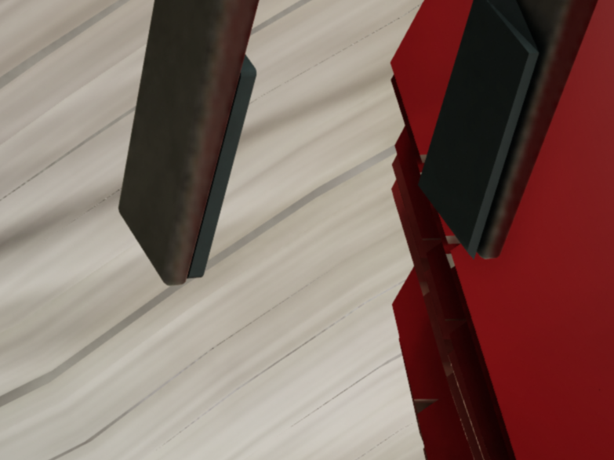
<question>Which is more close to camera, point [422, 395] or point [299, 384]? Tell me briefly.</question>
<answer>Closer: point [422, 395]</answer>
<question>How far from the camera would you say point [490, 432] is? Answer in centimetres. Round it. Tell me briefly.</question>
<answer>It's about 67 cm away.</answer>
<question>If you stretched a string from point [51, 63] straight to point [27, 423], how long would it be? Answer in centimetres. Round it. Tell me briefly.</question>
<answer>About 20 cm, straight-line.</answer>
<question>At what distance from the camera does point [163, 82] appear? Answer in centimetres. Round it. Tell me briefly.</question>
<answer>That's 61 cm.</answer>
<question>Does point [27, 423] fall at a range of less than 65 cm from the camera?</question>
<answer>Nope.</answer>
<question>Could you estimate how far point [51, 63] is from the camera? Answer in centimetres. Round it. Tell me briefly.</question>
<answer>Roughly 145 cm from the viewpoint.</answer>
